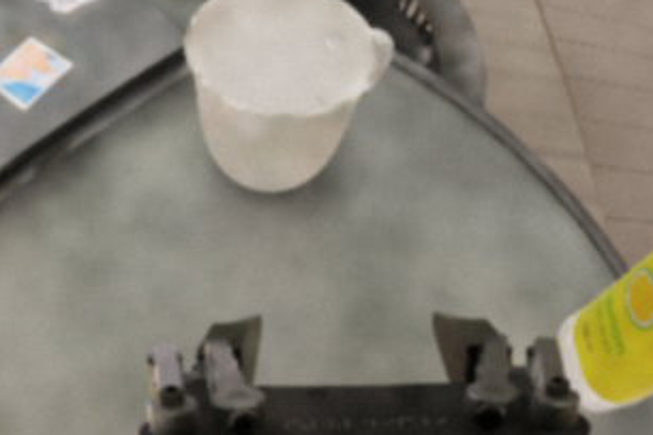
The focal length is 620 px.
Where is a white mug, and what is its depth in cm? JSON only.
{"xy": [285, 73], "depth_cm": 36.9}
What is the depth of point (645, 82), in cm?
160.2
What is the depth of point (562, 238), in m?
0.375
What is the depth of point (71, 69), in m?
0.363
